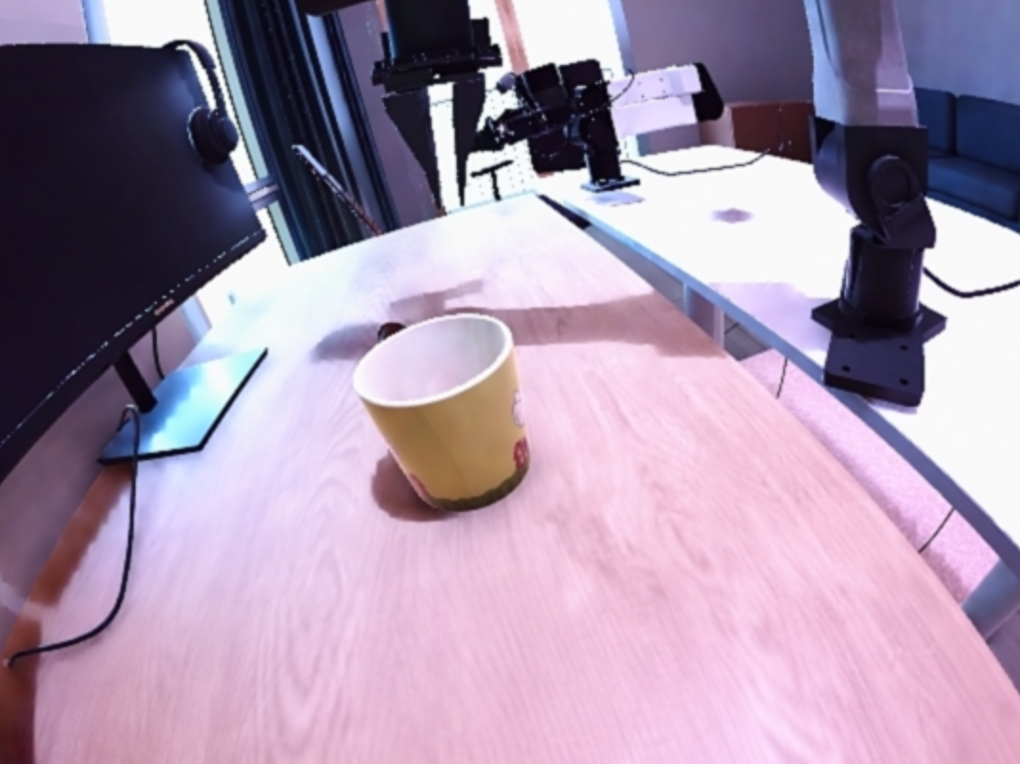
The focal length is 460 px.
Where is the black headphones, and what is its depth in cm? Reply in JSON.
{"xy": [222, 138], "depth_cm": 47.2}
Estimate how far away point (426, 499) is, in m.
0.240
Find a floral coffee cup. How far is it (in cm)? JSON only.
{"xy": [467, 463], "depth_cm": 21.4}
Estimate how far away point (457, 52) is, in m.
0.242
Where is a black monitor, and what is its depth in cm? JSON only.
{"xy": [94, 222], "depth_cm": 29.3}
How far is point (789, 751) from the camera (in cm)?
9.1
